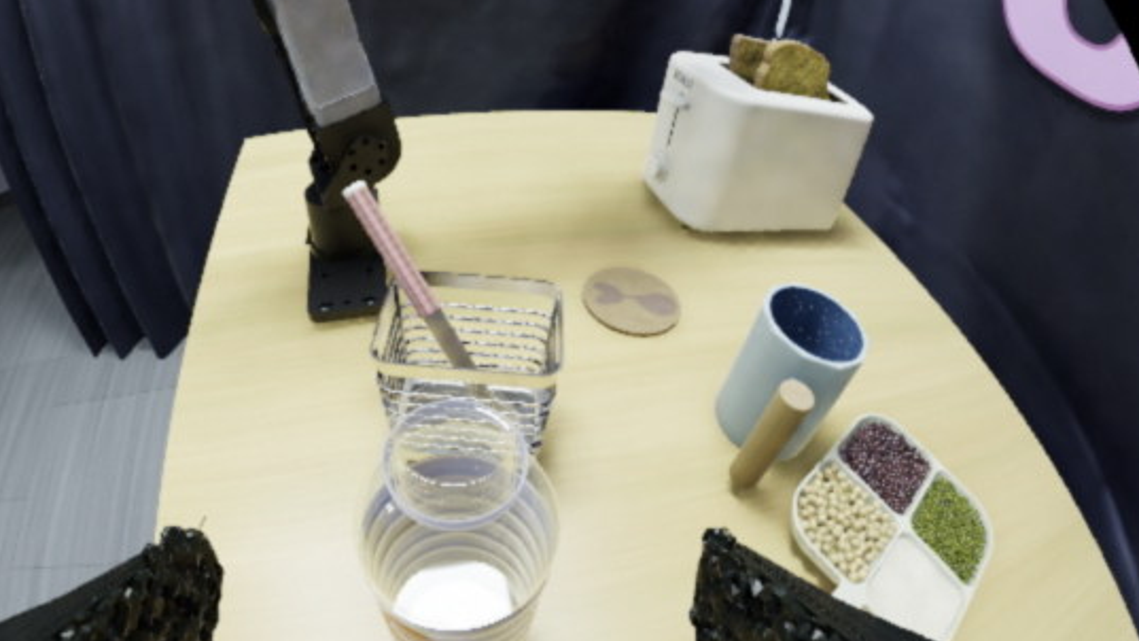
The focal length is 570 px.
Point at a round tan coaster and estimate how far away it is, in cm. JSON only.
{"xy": [609, 291], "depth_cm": 49.8}
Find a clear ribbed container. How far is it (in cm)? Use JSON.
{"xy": [433, 508], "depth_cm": 15.2}
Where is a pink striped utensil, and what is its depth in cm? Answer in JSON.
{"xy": [421, 304], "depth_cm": 34.0}
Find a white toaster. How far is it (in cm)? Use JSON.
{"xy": [732, 179], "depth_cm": 51.4}
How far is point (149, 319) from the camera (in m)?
1.32
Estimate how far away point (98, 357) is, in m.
1.41
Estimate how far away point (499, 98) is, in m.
1.02
